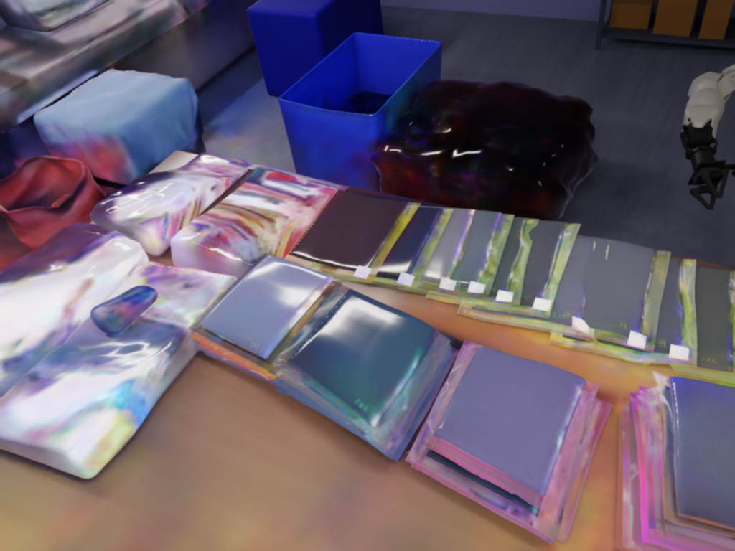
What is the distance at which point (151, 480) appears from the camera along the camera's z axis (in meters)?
1.356

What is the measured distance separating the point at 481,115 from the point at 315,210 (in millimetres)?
1389

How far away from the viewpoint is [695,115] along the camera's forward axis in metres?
1.781

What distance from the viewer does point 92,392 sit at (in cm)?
140.1

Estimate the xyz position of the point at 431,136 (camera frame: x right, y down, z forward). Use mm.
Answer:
(298, -651, 2941)

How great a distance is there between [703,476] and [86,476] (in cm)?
121.9

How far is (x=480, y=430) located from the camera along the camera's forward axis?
123.7 cm

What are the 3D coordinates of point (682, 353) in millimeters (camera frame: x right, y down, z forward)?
(692, 171, 1377)

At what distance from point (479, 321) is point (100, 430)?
2.968 feet

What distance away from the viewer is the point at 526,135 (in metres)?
2.831

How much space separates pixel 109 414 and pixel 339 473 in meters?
0.510

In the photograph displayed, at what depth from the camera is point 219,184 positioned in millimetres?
2059

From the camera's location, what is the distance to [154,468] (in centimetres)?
137.6

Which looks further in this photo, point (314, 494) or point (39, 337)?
point (39, 337)

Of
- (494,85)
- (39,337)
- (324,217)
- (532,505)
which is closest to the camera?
(532,505)

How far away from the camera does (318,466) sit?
1.329 meters

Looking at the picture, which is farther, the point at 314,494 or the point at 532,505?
the point at 314,494

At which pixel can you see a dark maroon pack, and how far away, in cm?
(354, 229), 184.8 cm
